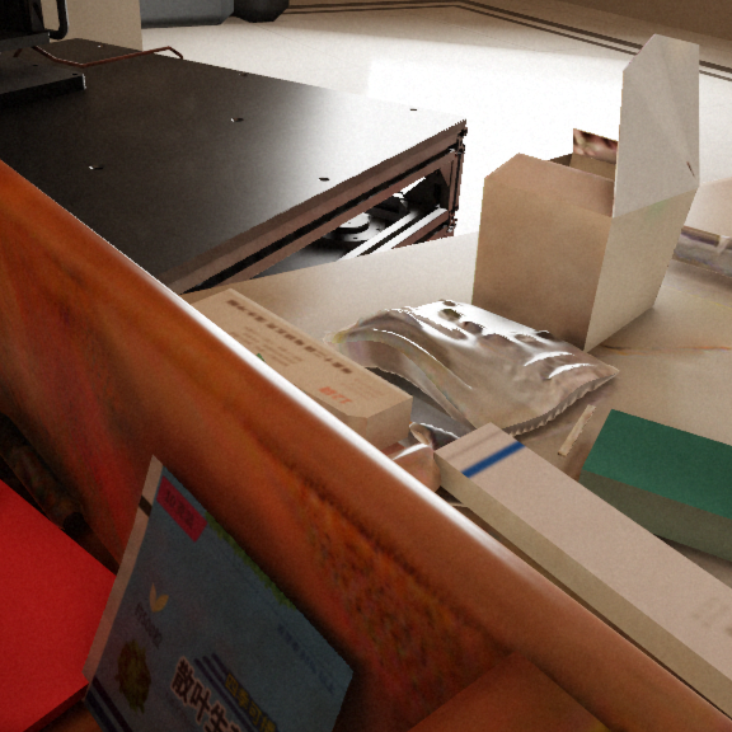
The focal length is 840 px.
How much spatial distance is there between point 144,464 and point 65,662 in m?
0.059

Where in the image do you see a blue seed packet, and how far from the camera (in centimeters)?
(235, 670), 18.0 centimeters

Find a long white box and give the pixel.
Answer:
[676, 630]

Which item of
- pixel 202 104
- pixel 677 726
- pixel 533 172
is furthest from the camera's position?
pixel 202 104

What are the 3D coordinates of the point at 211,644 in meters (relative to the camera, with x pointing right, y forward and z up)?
(-0.034, 0.187, -0.062)

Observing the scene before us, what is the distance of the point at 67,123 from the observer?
31.23 inches

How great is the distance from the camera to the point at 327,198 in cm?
68.5

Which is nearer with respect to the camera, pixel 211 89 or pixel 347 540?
pixel 347 540

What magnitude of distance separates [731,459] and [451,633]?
0.807ft

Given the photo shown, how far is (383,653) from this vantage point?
0.150 m

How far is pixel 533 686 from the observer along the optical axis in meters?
0.114

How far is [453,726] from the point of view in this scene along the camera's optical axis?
0.356 feet

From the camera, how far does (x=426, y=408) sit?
1.241 ft

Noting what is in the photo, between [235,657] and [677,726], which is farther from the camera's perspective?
[235,657]

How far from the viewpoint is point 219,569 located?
0.616 feet

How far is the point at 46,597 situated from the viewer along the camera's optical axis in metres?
0.246

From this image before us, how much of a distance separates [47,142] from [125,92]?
0.188m

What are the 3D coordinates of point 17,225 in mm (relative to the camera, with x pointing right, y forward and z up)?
(-101, 243, 41)

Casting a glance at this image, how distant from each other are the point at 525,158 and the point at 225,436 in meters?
0.303
